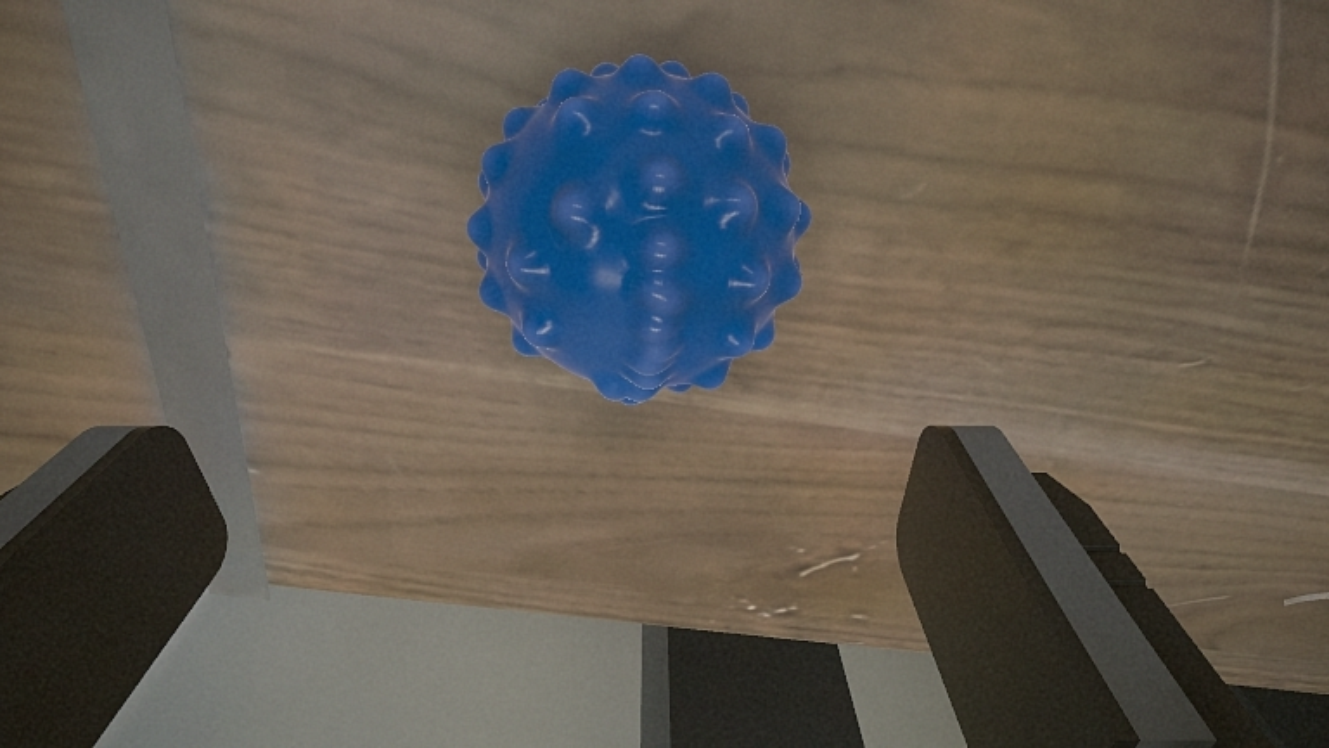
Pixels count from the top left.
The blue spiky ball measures 0.056 m across.
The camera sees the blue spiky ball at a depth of 0.097 m.
